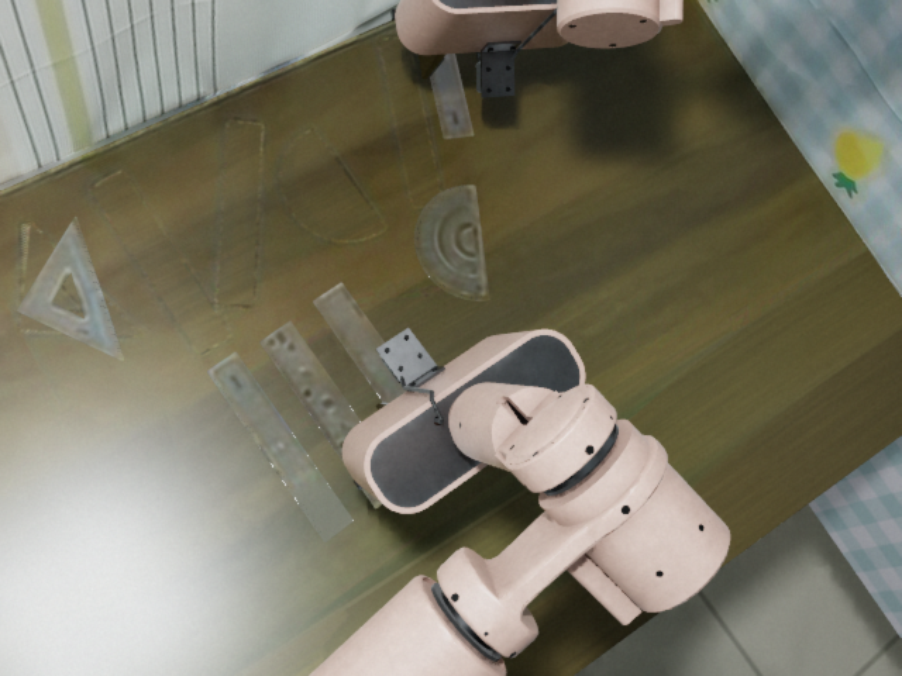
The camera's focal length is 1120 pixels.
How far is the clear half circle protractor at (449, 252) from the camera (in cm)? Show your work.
Physical size ≈ 9.4 cm
Endpoints: (442, 191), (455, 297)
Apparent size = √((455 − 442)² + (297 − 191)²) = 107 px
Depth = focal length × physical size / apparent size = 1120 × 9.4 / 107 = 98.4 cm
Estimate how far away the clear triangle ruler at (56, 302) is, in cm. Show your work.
Physical size ≈ 5.9 cm
Endpoints: (24, 314), (101, 288)
Apparent size = √((101 − 24)² + (314 − 288)²) = 81 px
Depth = focal length × physical size / apparent size = 1120 × 5.9 / 81 = 81.6 cm
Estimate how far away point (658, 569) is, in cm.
52.4
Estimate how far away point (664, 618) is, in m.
1.67
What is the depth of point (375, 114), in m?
0.96
